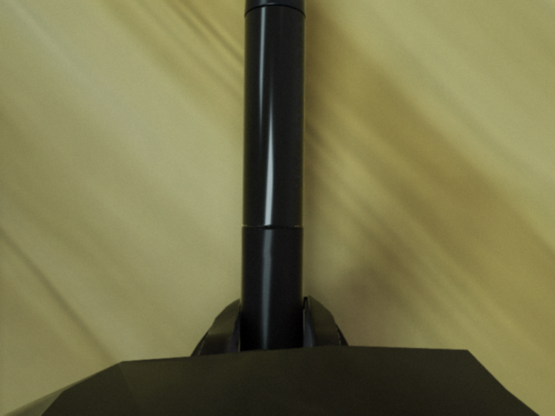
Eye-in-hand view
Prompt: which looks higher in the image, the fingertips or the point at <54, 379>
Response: the fingertips

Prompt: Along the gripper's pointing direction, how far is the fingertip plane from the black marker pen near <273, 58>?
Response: 2.1 centimeters

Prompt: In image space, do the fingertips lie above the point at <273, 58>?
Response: no

